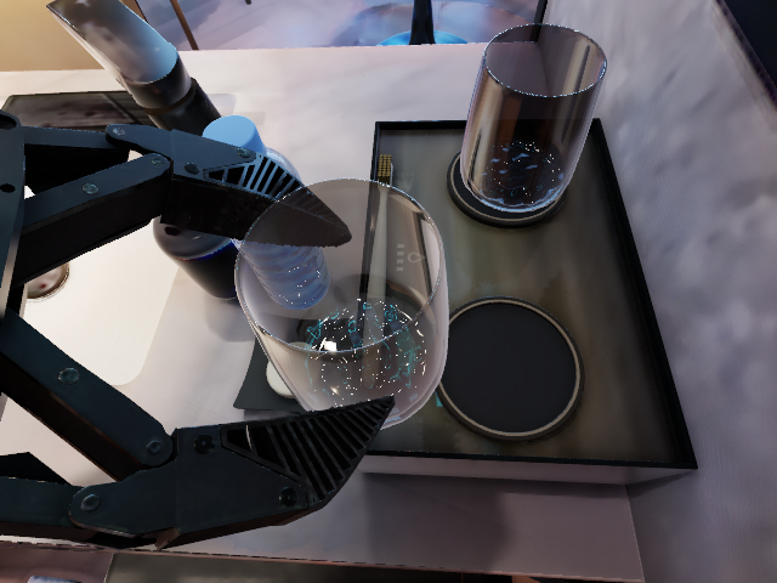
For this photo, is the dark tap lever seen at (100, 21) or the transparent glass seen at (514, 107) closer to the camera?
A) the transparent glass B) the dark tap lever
A
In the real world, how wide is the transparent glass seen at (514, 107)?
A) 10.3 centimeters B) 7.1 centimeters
B
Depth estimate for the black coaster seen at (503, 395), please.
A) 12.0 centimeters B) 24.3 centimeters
B
